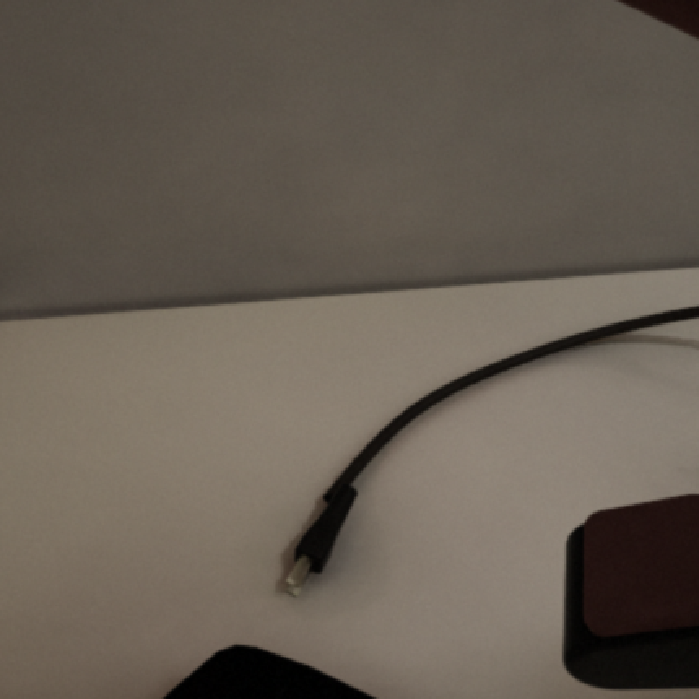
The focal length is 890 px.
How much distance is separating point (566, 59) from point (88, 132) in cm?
30.0

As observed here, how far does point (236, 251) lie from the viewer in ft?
2.050

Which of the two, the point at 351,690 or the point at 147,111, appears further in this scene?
the point at 147,111

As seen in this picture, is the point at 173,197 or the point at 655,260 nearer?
the point at 173,197

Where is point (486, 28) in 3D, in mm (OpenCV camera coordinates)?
(85, -194, 565)

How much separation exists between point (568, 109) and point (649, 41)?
0.208ft

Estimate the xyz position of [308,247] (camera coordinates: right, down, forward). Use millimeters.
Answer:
(-28, -69, 631)

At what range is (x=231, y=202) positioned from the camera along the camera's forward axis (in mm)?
605

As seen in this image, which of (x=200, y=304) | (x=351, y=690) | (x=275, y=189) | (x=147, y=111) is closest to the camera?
(x=351, y=690)

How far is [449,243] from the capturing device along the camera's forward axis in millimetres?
644

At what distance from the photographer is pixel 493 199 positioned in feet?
2.066

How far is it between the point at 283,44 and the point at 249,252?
13.8 centimetres

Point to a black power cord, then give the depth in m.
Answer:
(340,503), 0.443 m

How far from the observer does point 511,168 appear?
2.029 feet

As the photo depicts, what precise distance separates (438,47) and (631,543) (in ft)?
1.585

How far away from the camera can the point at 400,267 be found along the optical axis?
650mm

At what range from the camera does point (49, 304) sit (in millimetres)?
628

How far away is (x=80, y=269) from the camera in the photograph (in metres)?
0.616
